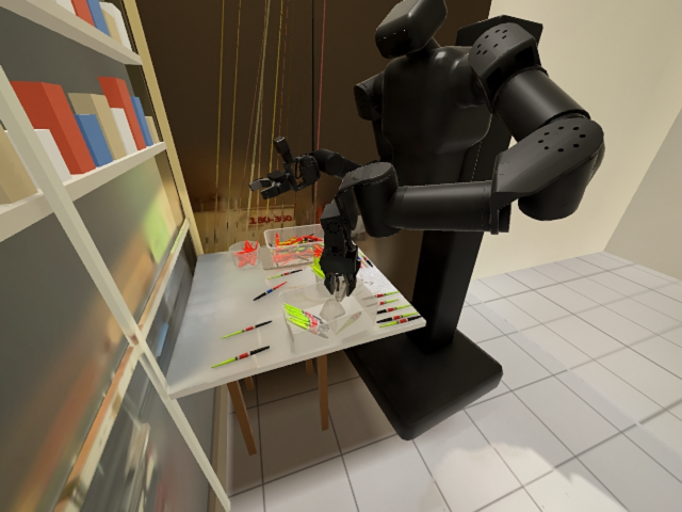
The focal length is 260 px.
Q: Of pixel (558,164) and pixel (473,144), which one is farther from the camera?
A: Pixel (473,144)
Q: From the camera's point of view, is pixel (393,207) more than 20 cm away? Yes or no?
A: Yes
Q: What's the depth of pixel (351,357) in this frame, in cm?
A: Approx. 128.1 cm
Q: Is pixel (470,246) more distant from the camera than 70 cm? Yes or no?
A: Yes
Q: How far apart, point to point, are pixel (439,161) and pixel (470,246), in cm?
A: Approx. 41.1 cm
